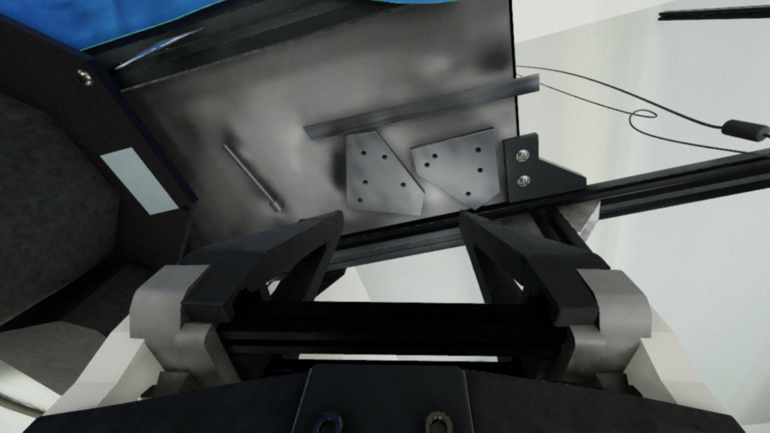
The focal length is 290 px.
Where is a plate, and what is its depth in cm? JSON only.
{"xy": [375, 165], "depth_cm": 20.8}
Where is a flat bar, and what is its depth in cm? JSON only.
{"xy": [448, 100], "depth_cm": 18.7}
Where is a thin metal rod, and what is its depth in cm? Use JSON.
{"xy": [276, 203], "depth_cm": 22.2}
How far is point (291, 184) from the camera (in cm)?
22.3
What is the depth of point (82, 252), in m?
0.17
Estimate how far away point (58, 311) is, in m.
0.17
